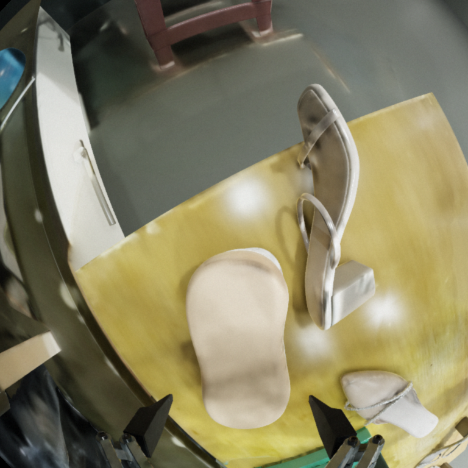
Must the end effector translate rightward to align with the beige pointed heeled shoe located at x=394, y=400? Yes
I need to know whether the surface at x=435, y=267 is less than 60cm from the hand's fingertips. Yes
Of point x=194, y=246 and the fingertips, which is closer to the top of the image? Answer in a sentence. Point x=194, y=246 is nearer the top of the image than the fingertips.
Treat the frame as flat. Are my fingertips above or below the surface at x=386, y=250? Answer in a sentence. In the frame, the fingertips are below the surface at x=386, y=250.
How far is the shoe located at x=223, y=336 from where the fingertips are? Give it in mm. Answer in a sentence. The separation between the fingertips and the shoe located at x=223, y=336 measures 62mm.
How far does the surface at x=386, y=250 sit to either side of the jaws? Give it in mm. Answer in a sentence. The lateral move that lines the hand up with the surface at x=386, y=250 is 192mm to the right.
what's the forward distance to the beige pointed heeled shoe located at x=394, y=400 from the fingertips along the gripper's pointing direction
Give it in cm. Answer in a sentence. Depth-wise, along the approach, the beige pointed heeled shoe located at x=394, y=400 lies in front of the fingers by 9.6cm.
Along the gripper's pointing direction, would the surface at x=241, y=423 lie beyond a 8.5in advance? No
